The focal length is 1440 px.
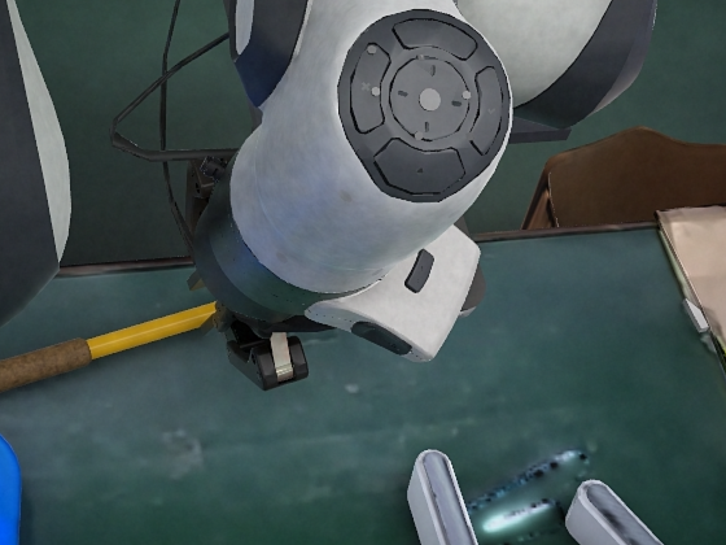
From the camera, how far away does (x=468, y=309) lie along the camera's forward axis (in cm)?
72.9

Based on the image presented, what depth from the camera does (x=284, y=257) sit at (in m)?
0.620

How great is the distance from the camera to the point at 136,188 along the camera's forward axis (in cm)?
190.0

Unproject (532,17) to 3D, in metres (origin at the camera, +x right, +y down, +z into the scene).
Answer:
(0.071, -0.106, 0.601)

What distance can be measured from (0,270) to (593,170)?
1.094 m

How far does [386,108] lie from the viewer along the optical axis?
20.75 inches

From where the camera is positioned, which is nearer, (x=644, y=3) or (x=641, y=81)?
(x=644, y=3)

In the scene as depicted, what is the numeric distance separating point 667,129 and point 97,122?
83.1 centimetres

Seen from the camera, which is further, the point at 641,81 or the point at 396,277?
the point at 641,81

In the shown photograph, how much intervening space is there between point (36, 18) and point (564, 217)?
0.916 metres

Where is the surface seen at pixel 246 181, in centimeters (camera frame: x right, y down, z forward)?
(-5.0, -3.9, 62.3)

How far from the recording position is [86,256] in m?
1.824

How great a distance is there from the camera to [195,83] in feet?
6.643

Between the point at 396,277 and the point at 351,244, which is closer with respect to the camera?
the point at 351,244

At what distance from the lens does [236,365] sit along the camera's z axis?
806 millimetres

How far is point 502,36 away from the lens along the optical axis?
602mm

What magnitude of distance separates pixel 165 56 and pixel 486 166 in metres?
0.258
